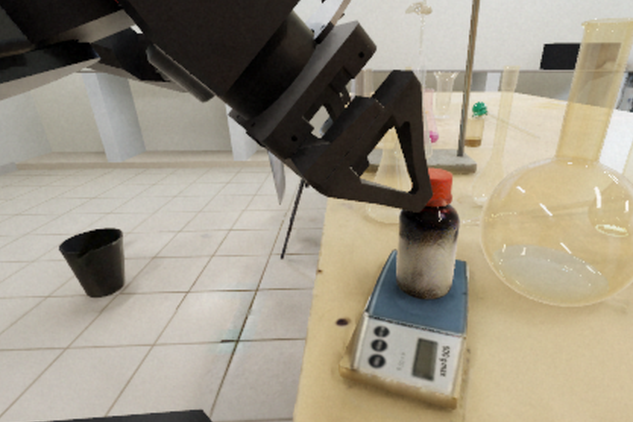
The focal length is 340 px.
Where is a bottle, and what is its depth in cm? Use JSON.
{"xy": [436, 225], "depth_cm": 23.9}
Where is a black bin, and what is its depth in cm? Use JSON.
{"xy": [107, 277], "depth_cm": 148.3}
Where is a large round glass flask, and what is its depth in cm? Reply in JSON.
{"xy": [568, 219], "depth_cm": 23.9}
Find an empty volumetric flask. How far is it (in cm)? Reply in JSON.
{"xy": [492, 169], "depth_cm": 46.2}
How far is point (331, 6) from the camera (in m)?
0.170
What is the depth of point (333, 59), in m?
0.137
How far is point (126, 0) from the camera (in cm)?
11.2
